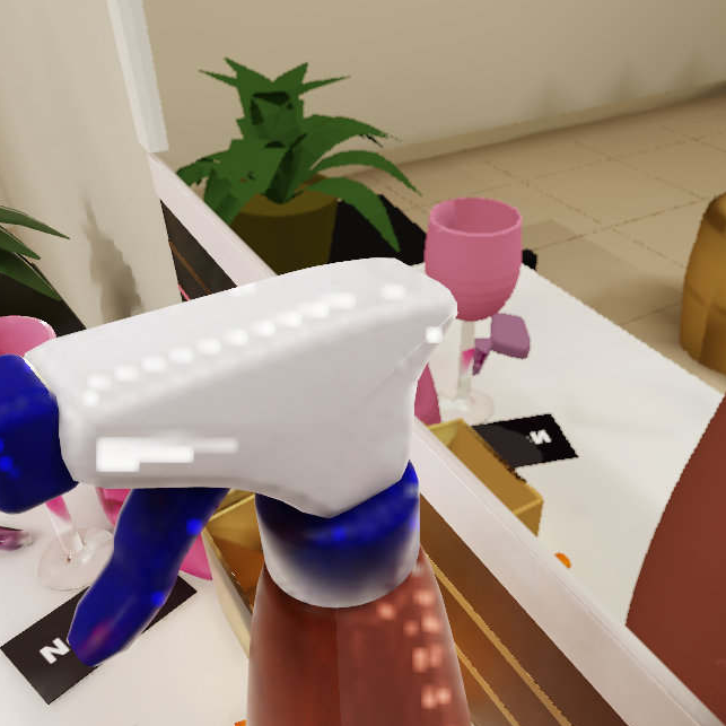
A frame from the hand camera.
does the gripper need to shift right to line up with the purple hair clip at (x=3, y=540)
No
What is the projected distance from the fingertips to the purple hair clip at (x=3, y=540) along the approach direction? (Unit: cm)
26.5cm
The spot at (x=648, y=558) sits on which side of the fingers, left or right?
Right
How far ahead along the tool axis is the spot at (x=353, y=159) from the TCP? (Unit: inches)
5.3in
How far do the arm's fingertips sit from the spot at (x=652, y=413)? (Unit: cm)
9.6cm
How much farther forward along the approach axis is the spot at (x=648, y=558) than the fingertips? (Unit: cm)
4.9cm
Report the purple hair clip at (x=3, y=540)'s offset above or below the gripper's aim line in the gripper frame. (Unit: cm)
Down by 5.1cm
